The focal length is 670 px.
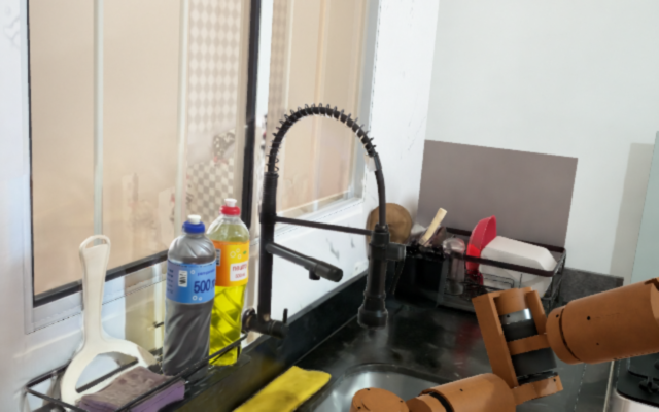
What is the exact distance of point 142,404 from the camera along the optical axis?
796 mm

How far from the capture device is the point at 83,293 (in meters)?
0.852

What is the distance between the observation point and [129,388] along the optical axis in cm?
83.9

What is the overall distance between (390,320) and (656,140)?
0.844 meters

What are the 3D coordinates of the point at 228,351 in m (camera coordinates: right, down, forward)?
(-0.147, 0.211, 0.969)

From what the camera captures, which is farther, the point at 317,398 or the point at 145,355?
the point at 317,398

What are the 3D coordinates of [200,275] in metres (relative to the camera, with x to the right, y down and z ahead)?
(-0.170, 0.092, 0.881)

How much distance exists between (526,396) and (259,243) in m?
0.535

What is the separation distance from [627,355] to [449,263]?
0.975 meters

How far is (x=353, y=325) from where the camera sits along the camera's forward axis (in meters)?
1.655

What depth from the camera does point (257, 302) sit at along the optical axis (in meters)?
1.222

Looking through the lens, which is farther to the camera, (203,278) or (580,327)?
(203,278)

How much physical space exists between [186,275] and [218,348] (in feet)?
0.486

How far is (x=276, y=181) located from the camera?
1175mm

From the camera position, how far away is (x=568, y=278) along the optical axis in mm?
1942

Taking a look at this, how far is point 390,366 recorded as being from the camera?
1460 millimetres

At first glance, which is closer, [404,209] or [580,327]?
[580,327]
